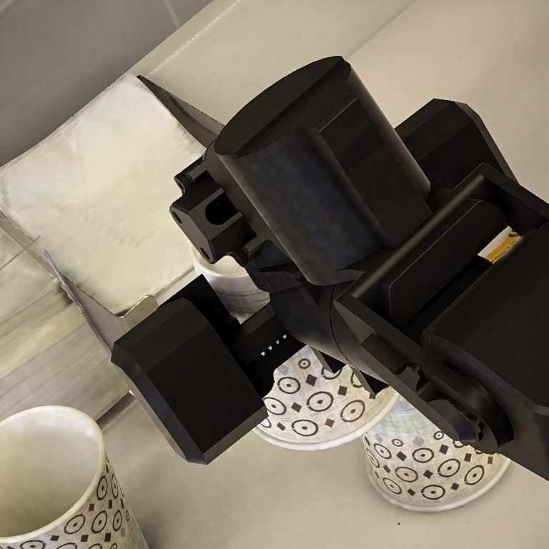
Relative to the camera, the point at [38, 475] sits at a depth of 101.8 centimetres.
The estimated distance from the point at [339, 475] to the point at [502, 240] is 19.1 centimetres.
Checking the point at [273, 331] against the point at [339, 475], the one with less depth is the point at [273, 331].
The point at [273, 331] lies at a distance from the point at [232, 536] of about 31.7 centimetres.
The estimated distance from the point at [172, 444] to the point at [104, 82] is 47.2 centimetres.
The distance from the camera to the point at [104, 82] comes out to 117.5 centimetres.
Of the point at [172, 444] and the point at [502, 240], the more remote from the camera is the point at [502, 240].
